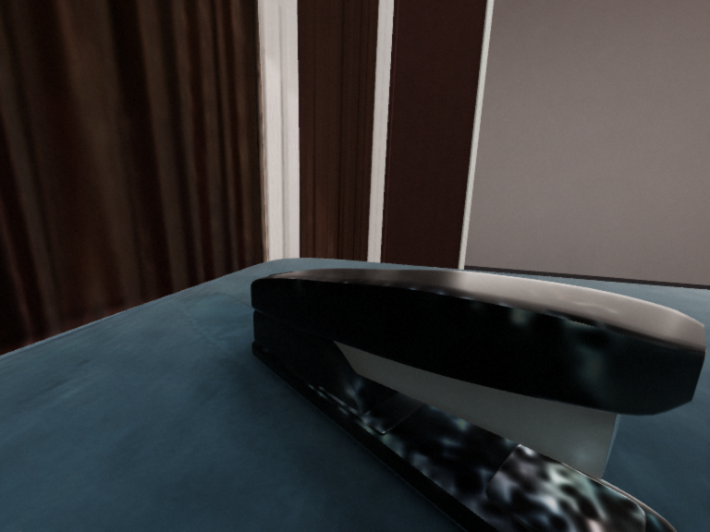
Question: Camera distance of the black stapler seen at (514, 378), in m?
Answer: 0.055

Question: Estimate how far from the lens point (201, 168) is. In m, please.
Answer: 0.342

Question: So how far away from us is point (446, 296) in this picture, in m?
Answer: 0.063

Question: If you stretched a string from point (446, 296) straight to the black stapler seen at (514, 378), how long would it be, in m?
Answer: 0.018

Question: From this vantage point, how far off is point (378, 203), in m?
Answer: 0.905

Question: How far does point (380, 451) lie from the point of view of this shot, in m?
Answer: 0.080

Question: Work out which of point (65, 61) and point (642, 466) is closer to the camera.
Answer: point (642, 466)

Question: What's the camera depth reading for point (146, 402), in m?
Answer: 0.103

